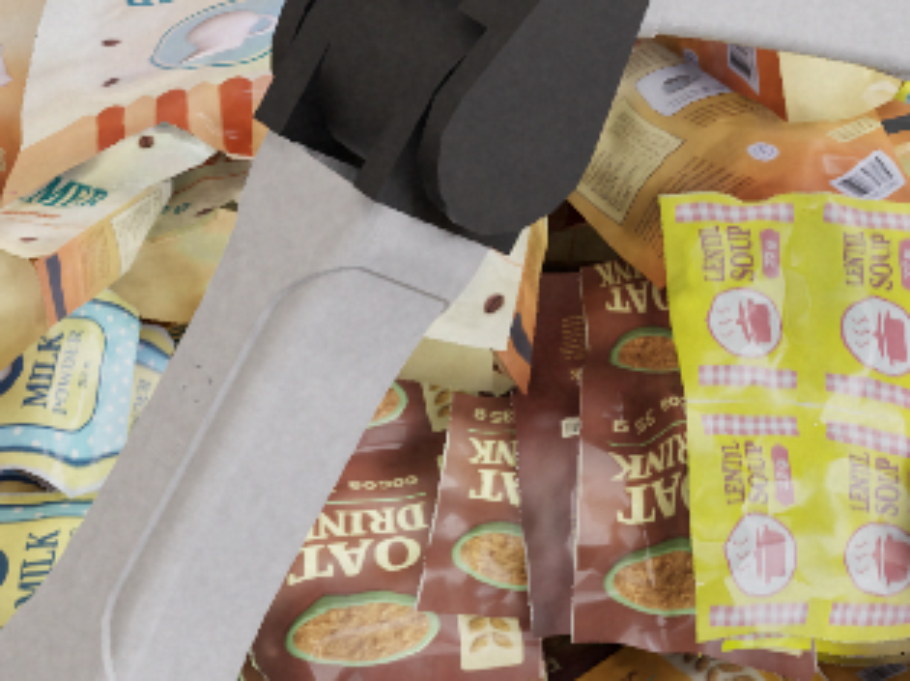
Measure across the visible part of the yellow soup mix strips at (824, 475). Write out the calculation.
Actual span: about 18.8 cm
Edge pixels: (824, 191), (824, 660)
Apparent span = 660 - 191 = 469 px
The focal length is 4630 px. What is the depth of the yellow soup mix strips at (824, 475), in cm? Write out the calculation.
Depth = focal length * actual span / apparent span = 4630 * 18.8 / 469 = 185.6 cm
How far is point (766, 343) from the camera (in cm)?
184.5
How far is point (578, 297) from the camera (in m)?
1.921
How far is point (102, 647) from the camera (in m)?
1.412
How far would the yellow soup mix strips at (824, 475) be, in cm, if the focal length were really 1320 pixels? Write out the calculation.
Depth = focal length * actual span / apparent span = 1320 * 18.8 / 469 = 52.9 cm
